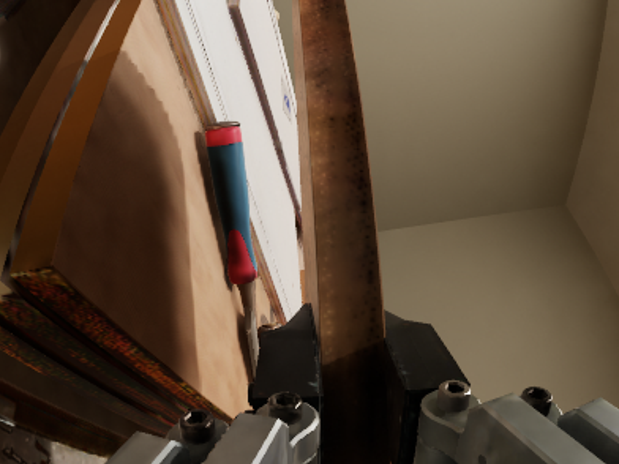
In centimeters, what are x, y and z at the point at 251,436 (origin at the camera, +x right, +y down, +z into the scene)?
(-0.7, 2.4, 4.8)

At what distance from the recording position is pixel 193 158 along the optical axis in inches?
13.09

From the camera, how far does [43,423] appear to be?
26.8 centimetres

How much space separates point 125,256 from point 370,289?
0.458ft

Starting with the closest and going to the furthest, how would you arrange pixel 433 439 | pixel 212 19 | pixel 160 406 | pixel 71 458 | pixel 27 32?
pixel 433 439
pixel 160 406
pixel 71 458
pixel 27 32
pixel 212 19

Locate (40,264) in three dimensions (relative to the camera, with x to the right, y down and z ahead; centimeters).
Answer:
(-9.3, 1.0, 13.7)

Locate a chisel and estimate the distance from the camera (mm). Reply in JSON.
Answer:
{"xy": [229, 133], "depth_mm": 343}

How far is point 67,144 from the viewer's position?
175 mm

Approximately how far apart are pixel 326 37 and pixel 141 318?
151 mm

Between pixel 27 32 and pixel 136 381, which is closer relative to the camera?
pixel 136 381

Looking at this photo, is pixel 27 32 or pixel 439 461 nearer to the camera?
pixel 439 461

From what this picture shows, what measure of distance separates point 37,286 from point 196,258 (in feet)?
0.521

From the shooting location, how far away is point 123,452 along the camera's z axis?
0.044m

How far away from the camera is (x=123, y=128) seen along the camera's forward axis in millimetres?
213

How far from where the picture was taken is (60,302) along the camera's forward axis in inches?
6.11

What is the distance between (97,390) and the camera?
0.218 meters

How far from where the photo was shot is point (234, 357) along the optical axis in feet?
1.163

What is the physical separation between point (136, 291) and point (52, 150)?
76mm
